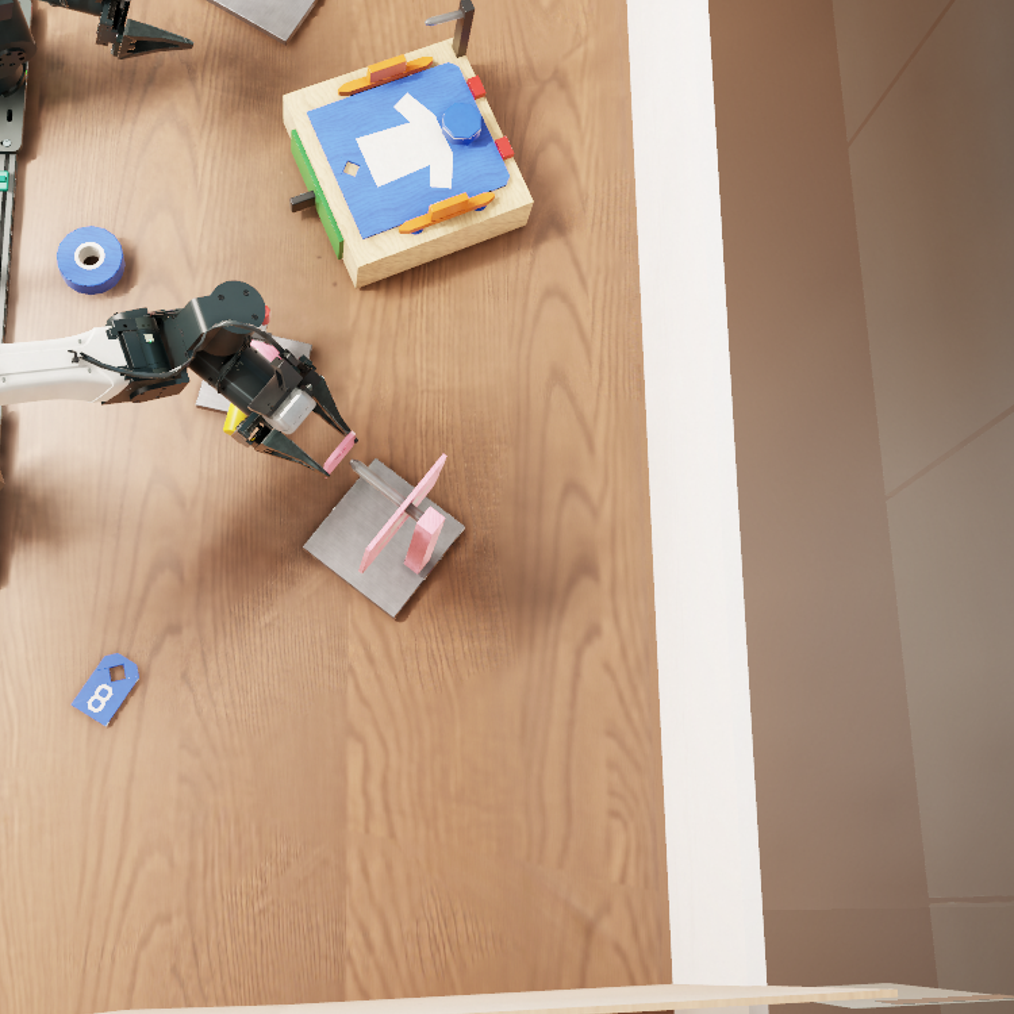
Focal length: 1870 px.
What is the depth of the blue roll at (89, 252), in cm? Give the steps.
Actual span ≈ 7.8 cm
Opposite edges: (84, 227), (97, 293)
Span in pixels = sqrt((97 - 84)^2 + (293 - 227)^2) = 67 px
Depth = focal length * actual span / span in pixels = 1870 * 7.8 / 67 = 217.7 cm
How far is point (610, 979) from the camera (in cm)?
202.0
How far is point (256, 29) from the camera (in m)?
2.309
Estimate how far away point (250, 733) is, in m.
2.036
